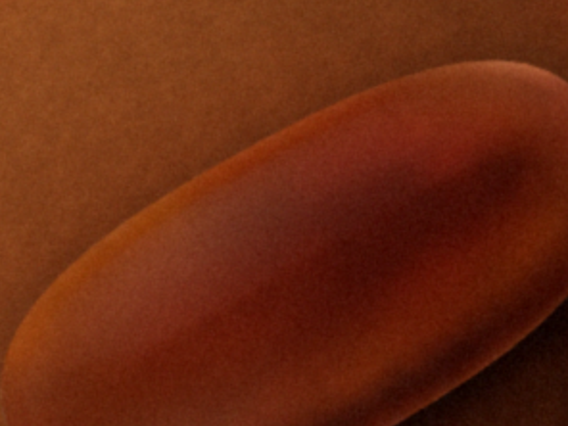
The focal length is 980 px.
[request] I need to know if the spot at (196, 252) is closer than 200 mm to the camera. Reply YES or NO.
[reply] YES
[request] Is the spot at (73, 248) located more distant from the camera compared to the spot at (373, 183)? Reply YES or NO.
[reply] YES
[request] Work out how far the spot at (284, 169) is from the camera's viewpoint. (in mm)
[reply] It's roughly 122 mm from the lens.
